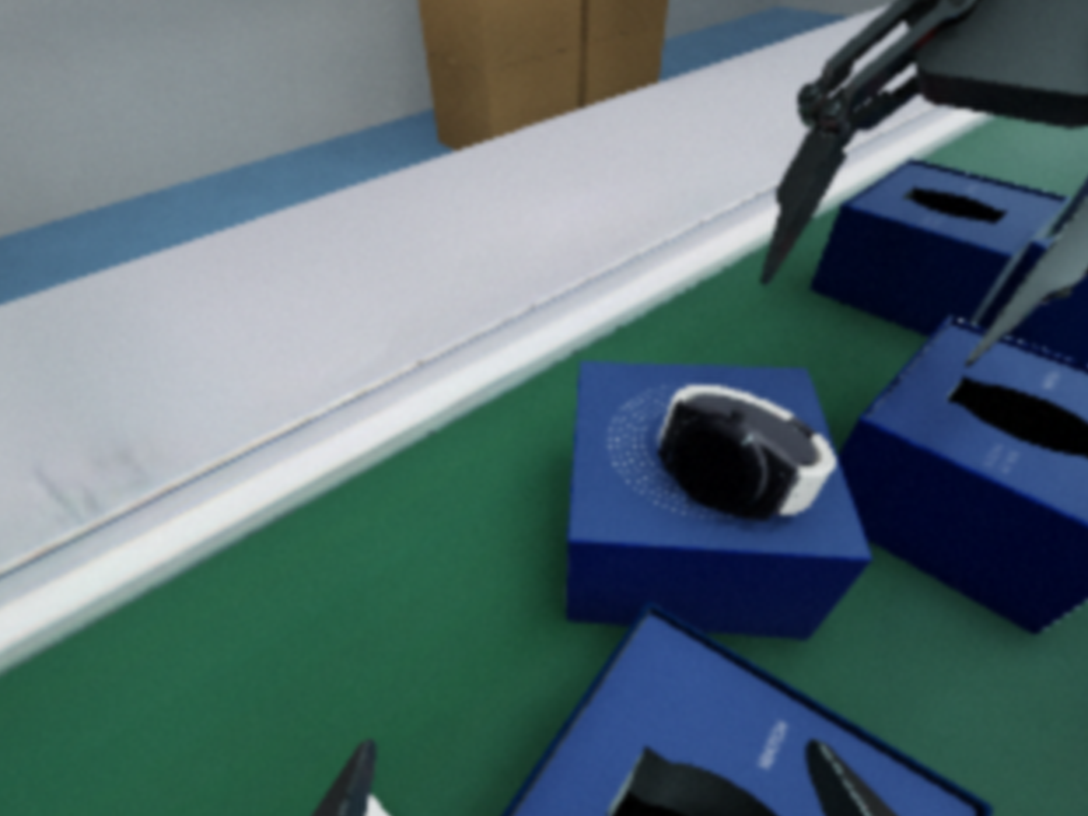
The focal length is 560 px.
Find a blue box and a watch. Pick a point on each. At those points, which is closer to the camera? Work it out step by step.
Blue box: pixel (946, 443), depth ≈ 27.4 cm
Watch: pixel (774, 457), depth ≈ 21.6 cm
Comparison: 21.6 < 27.4
Closer: watch
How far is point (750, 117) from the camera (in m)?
0.769
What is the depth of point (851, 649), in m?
0.283
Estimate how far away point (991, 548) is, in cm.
27.2
